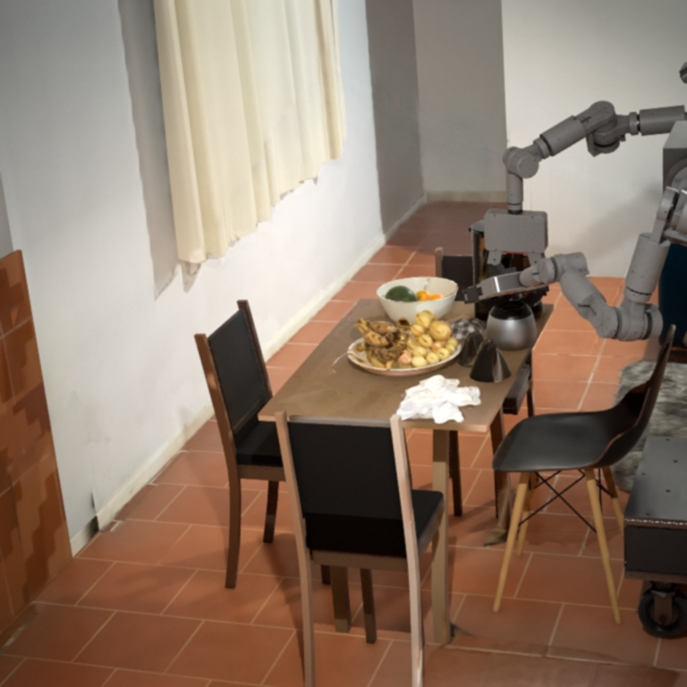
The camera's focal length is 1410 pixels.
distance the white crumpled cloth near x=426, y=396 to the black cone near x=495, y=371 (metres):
0.22
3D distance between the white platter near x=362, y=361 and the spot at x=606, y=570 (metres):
0.90
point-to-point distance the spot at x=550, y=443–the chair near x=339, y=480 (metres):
0.83
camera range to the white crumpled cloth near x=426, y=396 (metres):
3.68
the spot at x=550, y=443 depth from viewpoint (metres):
4.05
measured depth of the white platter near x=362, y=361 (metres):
3.98
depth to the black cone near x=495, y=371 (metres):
3.78
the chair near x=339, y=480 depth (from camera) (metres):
3.50
